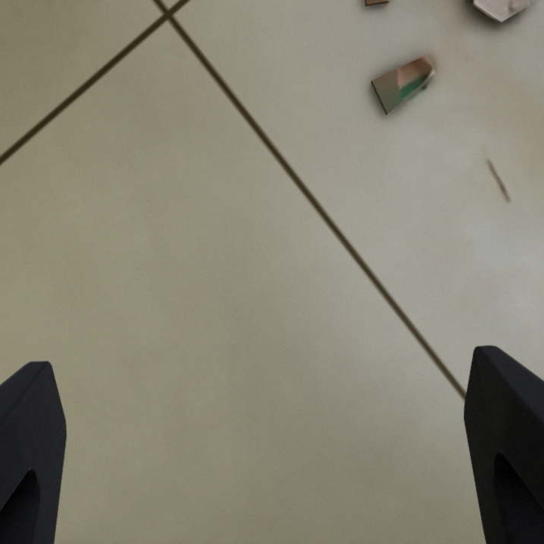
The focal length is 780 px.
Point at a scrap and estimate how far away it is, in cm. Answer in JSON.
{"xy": [403, 83], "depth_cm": 46.6}
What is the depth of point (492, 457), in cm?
10.2
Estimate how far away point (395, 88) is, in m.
0.466
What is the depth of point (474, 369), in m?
0.108
